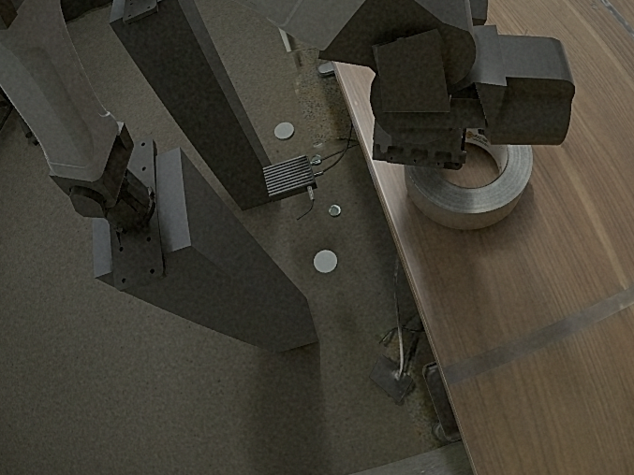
The distance from the camera to point (410,323) minus the distance to point (557,304) comes out to 86.4 cm.
The distance between the lens and point (213,458) is 119.3 cm.
The picture puts point (308,27) at a depth of 17.2 cm.
Point (148,255) lies at roughly 47.1 cm from the camera.
Of point (626,223) and point (375,414), the one nearer the lens is point (626,223).
The estimated distance from point (626,223) to point (375,414) is 95.7 cm.
distance from point (148,255) to point (557,304) is roughly 44.7 cm
